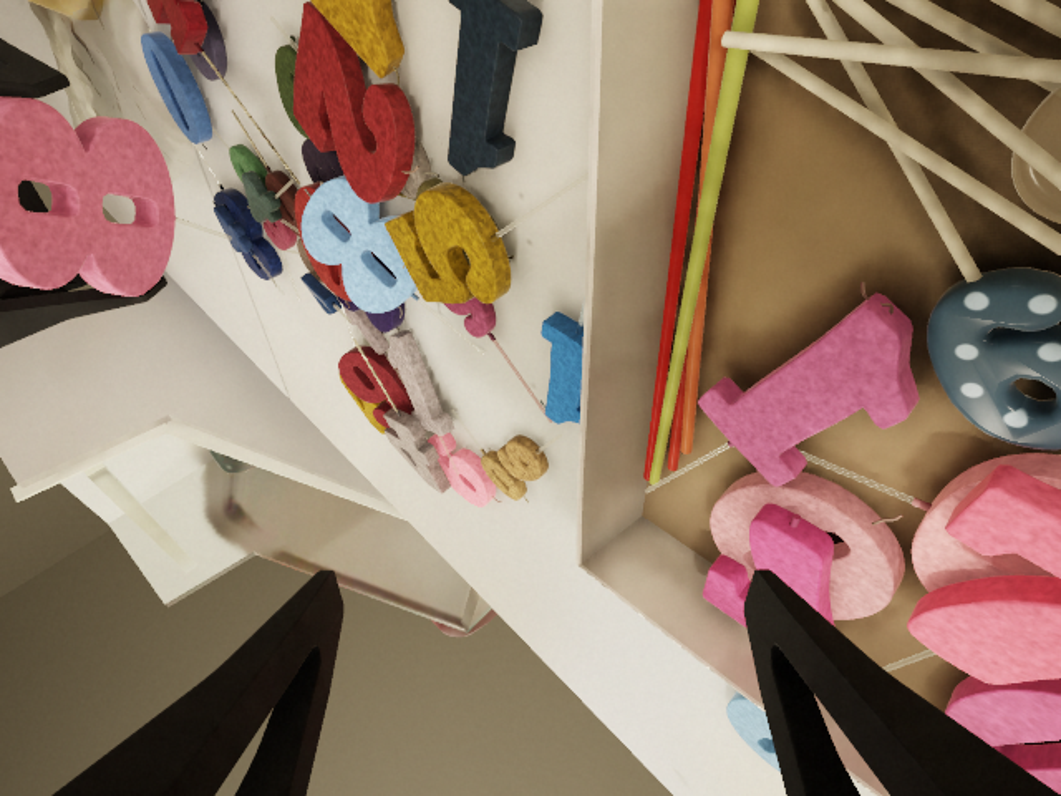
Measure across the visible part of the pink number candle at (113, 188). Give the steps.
True span ≈ 6.3 cm
Edges: (105, 293), (120, 117)
Apparent span = √((120 - 105)² + (293 - 117)²) = 177 px
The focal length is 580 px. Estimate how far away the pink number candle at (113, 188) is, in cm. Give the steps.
Depth = focal length × true span / apparent span = 580 × 6.3 / 177 = 20.6 cm
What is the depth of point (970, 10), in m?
0.116
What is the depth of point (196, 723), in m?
0.081
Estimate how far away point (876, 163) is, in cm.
14.3
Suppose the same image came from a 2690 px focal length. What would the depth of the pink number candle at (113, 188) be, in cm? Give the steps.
Depth = focal length × true span / apparent span = 2690 × 6.3 / 177 = 95.7 cm
